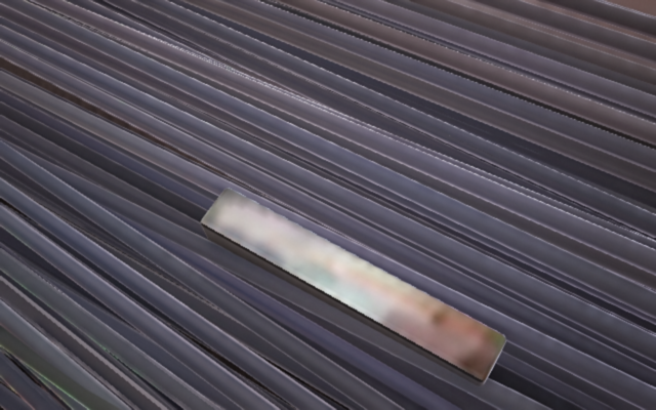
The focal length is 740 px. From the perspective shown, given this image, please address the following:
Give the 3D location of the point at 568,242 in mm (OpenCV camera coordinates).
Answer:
(129, 20, 399)

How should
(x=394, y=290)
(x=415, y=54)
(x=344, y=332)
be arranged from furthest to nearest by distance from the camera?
(x=415, y=54) > (x=344, y=332) > (x=394, y=290)

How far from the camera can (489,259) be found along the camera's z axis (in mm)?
383

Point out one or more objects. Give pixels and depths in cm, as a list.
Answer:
- dark rod [639, 75]: 43.8 cm
- thin rod [514, 7]: 46.9 cm
- flat rectangular bar [420, 332]: 36.5 cm

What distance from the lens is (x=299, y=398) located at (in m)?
0.365

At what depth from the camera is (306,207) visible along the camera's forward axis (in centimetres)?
41.0

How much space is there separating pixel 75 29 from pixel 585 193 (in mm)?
332

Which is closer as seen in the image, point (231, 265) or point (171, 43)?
point (231, 265)

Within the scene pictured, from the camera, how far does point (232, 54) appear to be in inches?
19.42

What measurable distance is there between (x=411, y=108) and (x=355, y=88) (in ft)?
0.124

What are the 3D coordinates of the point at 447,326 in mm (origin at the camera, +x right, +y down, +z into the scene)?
(59, 60, 366)

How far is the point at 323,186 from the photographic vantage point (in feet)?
1.349

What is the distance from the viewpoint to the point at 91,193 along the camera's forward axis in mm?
442

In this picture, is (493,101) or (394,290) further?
(493,101)

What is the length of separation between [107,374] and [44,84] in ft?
0.775

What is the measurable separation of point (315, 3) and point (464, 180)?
17.2cm

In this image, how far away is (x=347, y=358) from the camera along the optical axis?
15.82 inches

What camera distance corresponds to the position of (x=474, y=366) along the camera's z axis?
14.00 inches
